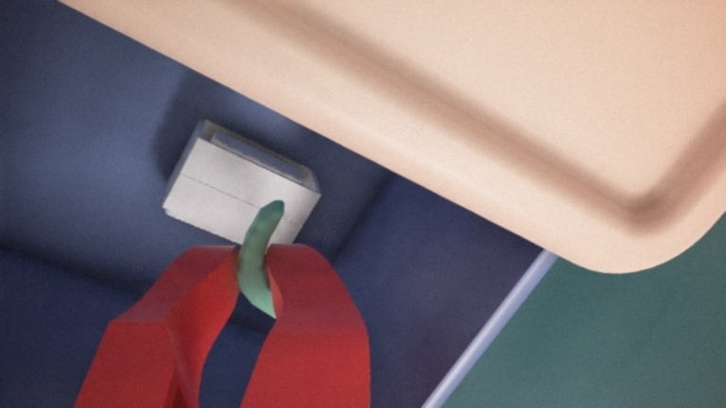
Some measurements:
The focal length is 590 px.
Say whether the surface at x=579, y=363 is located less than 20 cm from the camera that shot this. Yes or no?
no
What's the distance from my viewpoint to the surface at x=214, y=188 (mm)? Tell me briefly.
The surface at x=214, y=188 lies at roughly 136 mm from the camera.
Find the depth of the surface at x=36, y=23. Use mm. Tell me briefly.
Measured from the camera, the surface at x=36, y=23 is 127 mm away.
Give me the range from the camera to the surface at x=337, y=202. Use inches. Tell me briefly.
From the viewpoint of this photo, the surface at x=337, y=202 is 6 in away.
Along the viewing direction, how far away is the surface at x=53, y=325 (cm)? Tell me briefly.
The surface at x=53, y=325 has a depth from the camera of 13 cm.
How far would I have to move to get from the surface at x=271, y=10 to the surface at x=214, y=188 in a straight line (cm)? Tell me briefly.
The surface at x=271, y=10 and the surface at x=214, y=188 are 8 cm apart.
